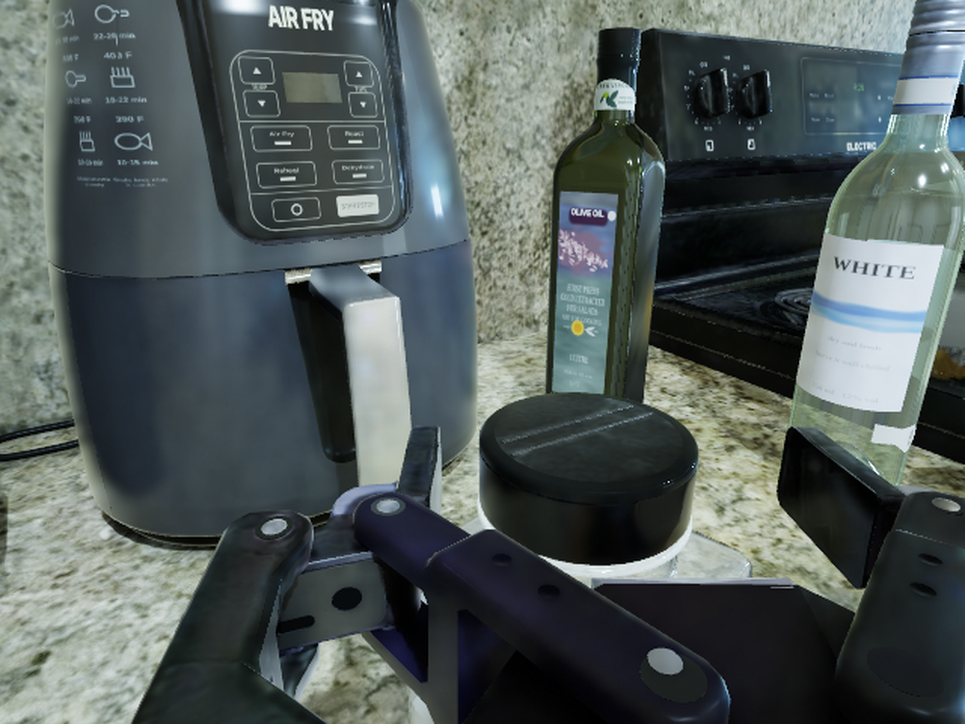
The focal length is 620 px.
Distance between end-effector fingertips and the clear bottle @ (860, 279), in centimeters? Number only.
29.4

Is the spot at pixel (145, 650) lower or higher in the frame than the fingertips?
lower

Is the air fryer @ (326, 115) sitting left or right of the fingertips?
left

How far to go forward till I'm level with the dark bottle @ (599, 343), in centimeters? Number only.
32.8

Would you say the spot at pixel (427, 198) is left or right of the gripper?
left

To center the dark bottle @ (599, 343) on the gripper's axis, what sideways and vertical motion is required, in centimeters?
6.6 right, 6.9 down

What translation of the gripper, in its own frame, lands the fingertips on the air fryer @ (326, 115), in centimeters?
10.8 left, 9.3 up, 17.8 forward

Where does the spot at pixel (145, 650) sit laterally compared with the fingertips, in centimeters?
19.7 left

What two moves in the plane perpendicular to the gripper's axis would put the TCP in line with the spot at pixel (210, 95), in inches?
6.2 left, 4.0 up

